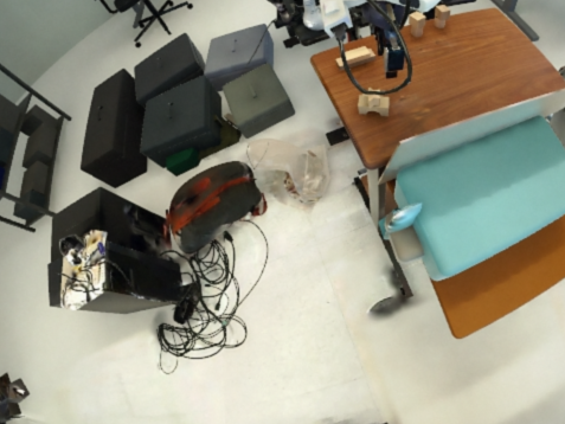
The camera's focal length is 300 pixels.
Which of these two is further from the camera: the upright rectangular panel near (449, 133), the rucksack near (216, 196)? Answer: The rucksack
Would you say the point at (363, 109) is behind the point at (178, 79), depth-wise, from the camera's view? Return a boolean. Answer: False
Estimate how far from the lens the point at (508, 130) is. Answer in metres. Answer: 0.483 meters
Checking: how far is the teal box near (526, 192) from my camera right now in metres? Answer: 0.440 meters
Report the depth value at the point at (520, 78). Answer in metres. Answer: 0.499 meters
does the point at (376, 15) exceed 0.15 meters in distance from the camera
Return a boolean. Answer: True
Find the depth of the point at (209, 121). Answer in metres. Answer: 1.468 meters
